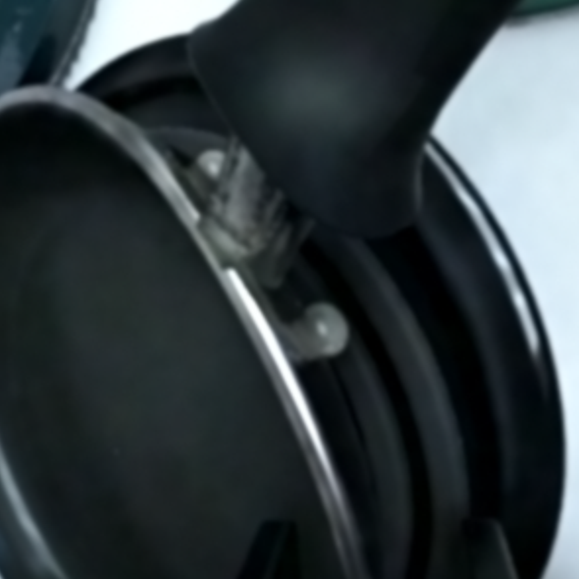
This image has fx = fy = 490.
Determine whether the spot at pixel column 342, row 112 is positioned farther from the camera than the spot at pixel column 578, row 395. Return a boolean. False
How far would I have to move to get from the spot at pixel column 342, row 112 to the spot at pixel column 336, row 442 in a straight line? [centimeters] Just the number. 4.8
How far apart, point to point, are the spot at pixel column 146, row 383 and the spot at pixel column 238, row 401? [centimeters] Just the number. 3.2
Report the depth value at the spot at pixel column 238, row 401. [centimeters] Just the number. 11.7
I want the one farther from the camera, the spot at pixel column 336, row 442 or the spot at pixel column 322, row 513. spot at pixel column 322, row 513
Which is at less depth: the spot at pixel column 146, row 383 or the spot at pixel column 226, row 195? spot at pixel column 226, row 195
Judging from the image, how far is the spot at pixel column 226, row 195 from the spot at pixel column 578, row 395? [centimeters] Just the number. 8.0
